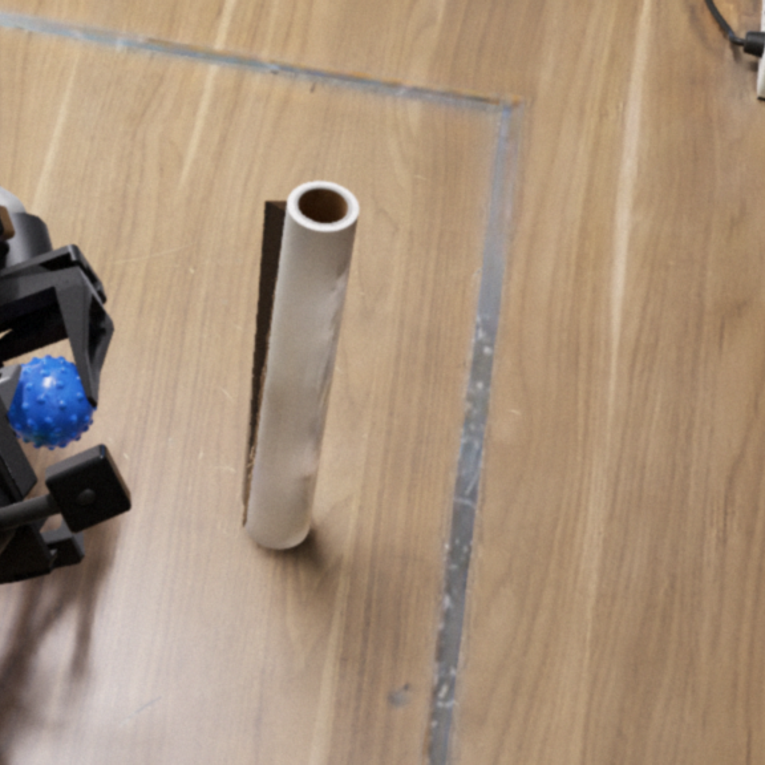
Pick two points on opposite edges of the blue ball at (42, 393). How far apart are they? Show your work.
True size ≈ 6.0 cm
Edge pixels: (27, 364), (68, 444)
Size in pixels = √((68 - 27)² + (444 - 364)²) = 90 px
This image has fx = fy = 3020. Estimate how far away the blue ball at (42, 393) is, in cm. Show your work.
Depth = focal length · true size / size in pixels = 3020 · 6.0 / 90 = 201.3 cm
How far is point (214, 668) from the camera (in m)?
2.027
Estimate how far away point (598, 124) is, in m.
2.448
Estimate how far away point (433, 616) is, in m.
2.078
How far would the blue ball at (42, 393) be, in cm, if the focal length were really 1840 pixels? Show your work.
Depth = focal length · true size / size in pixels = 1840 · 6.0 / 90 = 122.7 cm
